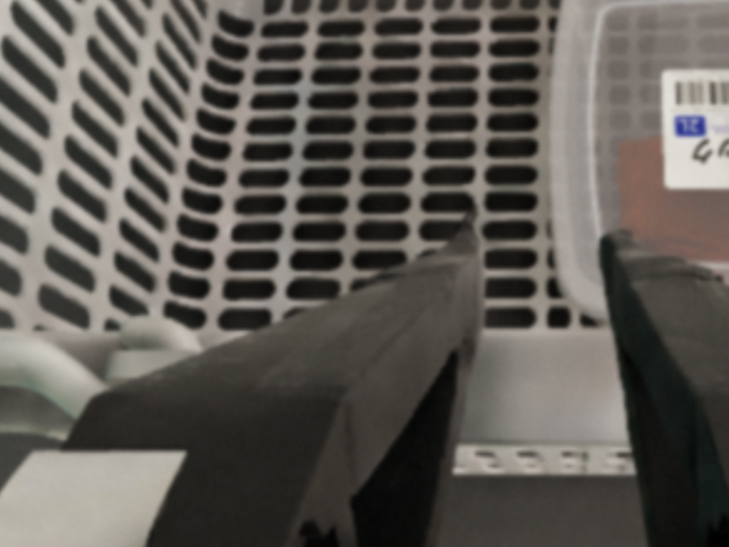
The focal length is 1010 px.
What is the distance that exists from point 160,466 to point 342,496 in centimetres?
1.7

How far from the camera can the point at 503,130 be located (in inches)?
19.18

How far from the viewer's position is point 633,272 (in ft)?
0.45

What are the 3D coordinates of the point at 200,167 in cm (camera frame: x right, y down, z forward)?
(-7.8, -5.2, 51.2)

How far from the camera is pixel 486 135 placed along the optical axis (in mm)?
476

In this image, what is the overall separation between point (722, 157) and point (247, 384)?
0.994 feet

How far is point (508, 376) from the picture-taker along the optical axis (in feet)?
0.59

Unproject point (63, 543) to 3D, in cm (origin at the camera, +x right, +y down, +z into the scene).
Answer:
(-2.4, 2.2, 8.7)

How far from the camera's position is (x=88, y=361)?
0.650 feet

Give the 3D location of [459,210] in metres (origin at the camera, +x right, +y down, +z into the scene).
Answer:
(0.045, -0.030, 0.475)

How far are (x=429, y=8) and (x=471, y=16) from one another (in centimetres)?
2.2

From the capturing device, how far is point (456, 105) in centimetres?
49.8

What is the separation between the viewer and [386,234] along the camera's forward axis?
47.7 cm

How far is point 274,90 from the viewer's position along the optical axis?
1.672ft

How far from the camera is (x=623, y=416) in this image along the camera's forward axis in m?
0.17
